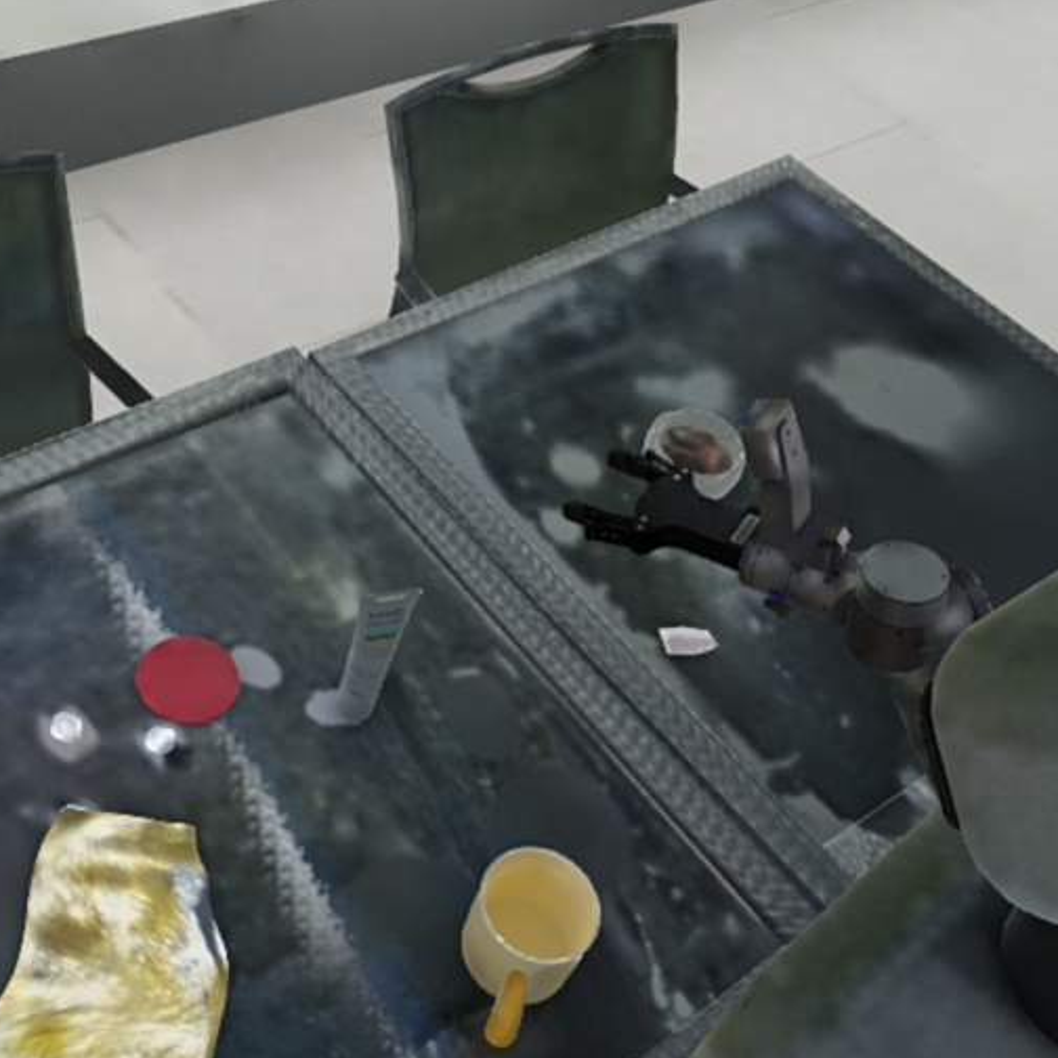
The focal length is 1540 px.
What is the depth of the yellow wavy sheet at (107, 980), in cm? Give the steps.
Real size ~ 15.5 cm
Edges: (18, 961), (224, 1007)
Size in pixels = sqrt((224 - 18)**2 + (1007 - 961)**2) = 211 px
Distance = focal length * real size / size in pixels = 1540 * 15.5 / 211 = 113.1 cm
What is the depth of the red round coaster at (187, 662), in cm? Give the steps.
Real size ~ 8.8 cm
Edges: (136, 680), (238, 680)
Size in pixels = 238 - 136 = 102 px
Distance = focal length * real size / size in pixels = 1540 * 8.8 / 102 = 132.9 cm
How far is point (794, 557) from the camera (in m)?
1.185
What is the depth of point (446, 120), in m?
1.842
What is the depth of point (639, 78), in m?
2.017
